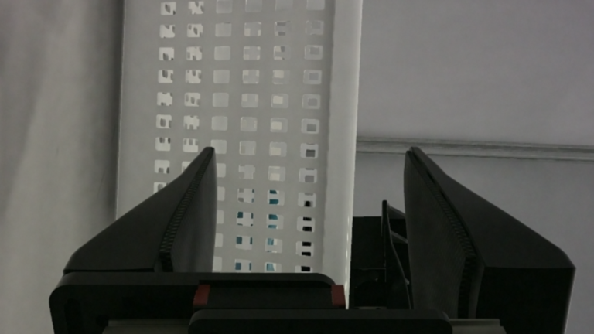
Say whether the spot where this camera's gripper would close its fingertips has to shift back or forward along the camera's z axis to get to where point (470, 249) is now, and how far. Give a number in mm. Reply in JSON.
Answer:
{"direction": "back", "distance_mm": 68}

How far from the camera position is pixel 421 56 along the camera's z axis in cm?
90.7

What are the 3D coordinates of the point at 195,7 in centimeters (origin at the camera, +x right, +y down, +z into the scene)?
(-6.7, -10.5, 41.0)

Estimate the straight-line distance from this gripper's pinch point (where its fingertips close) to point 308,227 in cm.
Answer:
33.1

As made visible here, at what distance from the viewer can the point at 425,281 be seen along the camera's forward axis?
7.09 inches

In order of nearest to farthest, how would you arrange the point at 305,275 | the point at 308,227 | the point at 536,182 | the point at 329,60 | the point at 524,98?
the point at 305,275
the point at 329,60
the point at 308,227
the point at 524,98
the point at 536,182

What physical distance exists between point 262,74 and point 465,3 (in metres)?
0.592

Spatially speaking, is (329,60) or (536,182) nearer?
(329,60)

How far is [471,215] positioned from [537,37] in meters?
0.763

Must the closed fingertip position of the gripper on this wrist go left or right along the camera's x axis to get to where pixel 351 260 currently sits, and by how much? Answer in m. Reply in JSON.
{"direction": "right", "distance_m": 0.048}

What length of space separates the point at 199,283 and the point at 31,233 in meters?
0.115

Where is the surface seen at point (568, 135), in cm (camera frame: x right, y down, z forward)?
(48.8, -5.6, 111.4)

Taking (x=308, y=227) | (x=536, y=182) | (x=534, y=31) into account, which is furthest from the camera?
(x=536, y=182)

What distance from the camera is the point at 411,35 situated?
0.858 meters

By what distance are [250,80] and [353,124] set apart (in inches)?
9.90

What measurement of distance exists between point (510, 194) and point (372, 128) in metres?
0.286

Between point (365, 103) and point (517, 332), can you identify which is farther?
point (365, 103)

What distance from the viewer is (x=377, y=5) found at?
2.626 ft

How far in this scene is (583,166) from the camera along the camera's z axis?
117.0 cm

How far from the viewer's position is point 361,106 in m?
1.068

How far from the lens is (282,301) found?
126mm

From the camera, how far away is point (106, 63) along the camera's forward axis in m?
0.278

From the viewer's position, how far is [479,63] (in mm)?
911

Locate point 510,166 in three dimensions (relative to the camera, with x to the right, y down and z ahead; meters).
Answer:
(0.406, -0.001, 1.179)

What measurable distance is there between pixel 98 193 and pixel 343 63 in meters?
0.124

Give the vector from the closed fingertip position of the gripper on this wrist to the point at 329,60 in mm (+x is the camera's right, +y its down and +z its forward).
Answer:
(8, -51, 42)

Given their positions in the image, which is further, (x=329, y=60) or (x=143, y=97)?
(x=143, y=97)
